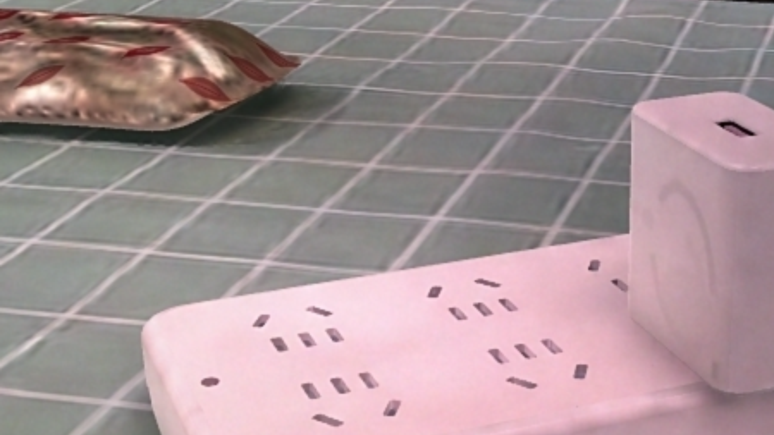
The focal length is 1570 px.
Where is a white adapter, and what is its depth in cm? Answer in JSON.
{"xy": [742, 310], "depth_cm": 31.8}
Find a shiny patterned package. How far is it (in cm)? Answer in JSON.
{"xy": [43, 61], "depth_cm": 59.2}
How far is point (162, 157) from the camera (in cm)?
57.2
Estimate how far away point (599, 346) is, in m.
0.350
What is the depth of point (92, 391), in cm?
39.5
